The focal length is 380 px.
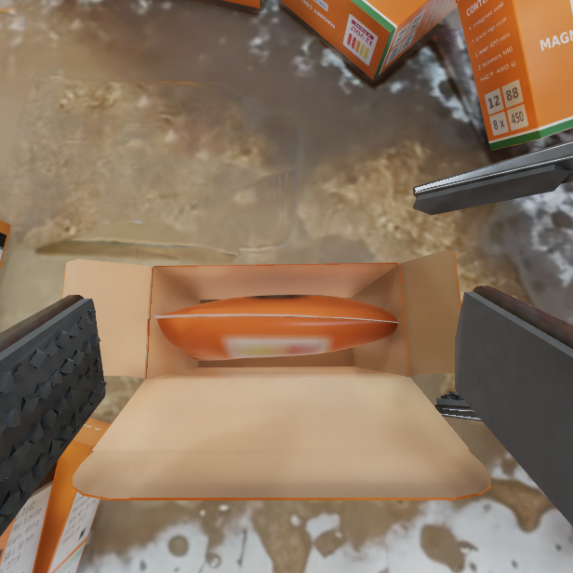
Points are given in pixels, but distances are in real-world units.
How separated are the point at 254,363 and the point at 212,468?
160mm

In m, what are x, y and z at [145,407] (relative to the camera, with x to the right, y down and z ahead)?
(-0.048, 0.041, 0.129)

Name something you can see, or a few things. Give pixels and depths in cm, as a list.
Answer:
- orange packet [297, 320]: 16.5 cm

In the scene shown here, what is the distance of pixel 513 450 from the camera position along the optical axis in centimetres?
7.2

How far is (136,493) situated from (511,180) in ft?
0.53

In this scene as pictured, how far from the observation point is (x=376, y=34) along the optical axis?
259mm

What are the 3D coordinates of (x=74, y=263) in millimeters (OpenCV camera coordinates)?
(-76, -8, 133)

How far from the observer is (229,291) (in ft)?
0.75

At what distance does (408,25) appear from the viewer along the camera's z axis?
26.3cm

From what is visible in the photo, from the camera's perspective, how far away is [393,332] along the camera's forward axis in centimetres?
17.2

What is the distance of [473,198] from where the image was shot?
168 mm

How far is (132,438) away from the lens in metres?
0.11

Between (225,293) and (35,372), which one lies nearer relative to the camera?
(35,372)

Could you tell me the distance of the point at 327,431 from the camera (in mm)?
117

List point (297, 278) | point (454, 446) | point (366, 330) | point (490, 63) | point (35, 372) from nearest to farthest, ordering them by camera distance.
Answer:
point (35, 372)
point (454, 446)
point (366, 330)
point (297, 278)
point (490, 63)

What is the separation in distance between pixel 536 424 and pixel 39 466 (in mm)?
82

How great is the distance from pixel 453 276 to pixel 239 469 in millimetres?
89

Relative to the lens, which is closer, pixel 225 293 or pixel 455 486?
pixel 455 486
